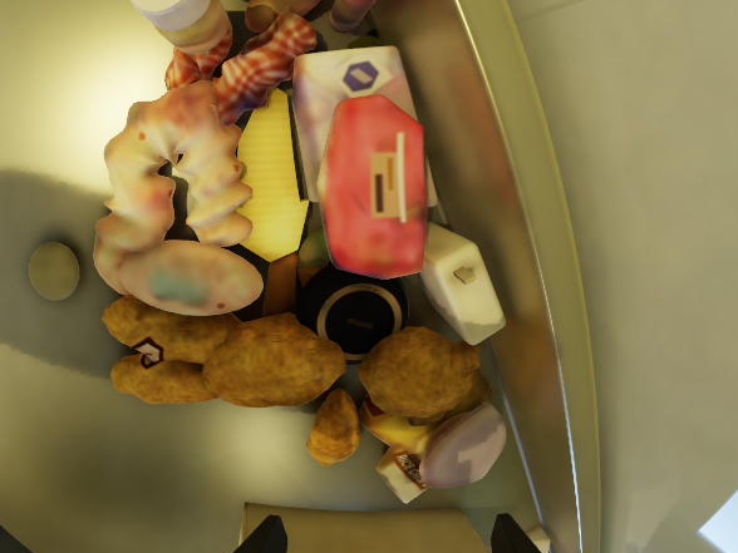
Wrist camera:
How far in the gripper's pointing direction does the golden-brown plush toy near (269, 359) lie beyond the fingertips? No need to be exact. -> approximately 11 centimetres
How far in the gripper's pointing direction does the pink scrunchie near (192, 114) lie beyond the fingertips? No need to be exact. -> approximately 11 centimetres
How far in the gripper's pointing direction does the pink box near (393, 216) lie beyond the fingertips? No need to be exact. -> approximately 12 centimetres
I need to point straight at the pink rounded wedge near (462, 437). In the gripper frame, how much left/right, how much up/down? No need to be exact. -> 5 centimetres right, 10 centimetres down
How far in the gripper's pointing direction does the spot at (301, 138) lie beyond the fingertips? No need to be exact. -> approximately 14 centimetres
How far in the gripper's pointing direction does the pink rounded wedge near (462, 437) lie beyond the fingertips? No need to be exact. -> approximately 14 centimetres
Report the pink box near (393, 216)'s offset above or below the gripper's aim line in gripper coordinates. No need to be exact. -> 6 centimetres up
